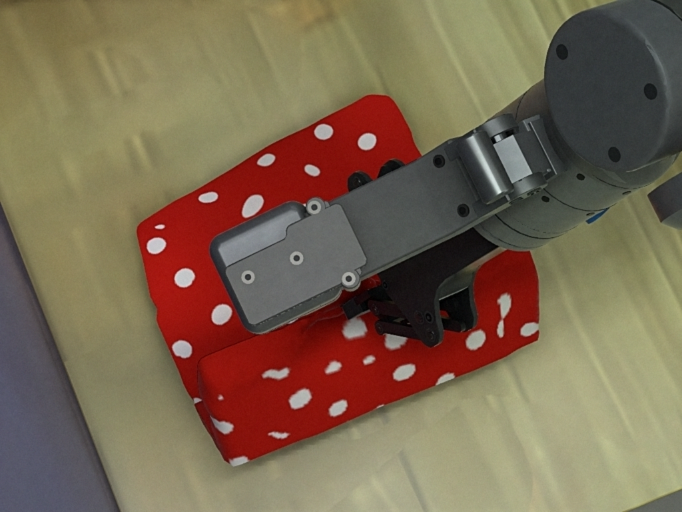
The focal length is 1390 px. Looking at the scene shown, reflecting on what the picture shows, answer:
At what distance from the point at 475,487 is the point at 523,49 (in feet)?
0.92

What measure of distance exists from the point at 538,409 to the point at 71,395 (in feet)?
0.93

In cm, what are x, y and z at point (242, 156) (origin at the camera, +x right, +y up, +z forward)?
(-6.2, 6.2, 86.7)

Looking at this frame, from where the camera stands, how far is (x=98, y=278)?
0.85 metres

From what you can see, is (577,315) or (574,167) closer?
(574,167)

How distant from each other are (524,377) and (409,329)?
0.20m

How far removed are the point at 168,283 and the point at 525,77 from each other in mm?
261

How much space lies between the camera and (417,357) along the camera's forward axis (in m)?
0.74

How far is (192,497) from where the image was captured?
82.1 cm

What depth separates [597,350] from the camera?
33.15 inches

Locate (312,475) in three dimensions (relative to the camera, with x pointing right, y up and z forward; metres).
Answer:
(-0.017, -0.130, 0.825)

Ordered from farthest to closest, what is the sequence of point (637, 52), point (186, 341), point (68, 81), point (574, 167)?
point (68, 81) > point (186, 341) > point (574, 167) > point (637, 52)

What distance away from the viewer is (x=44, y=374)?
2.535ft

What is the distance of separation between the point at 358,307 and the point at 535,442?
19.4cm

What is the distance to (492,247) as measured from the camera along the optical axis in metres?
0.59

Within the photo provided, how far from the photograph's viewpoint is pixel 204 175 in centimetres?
86.5

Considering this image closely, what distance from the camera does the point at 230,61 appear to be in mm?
881

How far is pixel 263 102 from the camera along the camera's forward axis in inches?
34.46

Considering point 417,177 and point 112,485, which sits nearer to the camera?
point 417,177

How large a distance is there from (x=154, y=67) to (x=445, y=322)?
313 millimetres

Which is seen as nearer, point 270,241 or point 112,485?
point 270,241

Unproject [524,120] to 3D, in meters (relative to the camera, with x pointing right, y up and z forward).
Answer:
(0.069, 0.051, 0.521)

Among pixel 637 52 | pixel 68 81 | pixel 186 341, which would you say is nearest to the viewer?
pixel 637 52
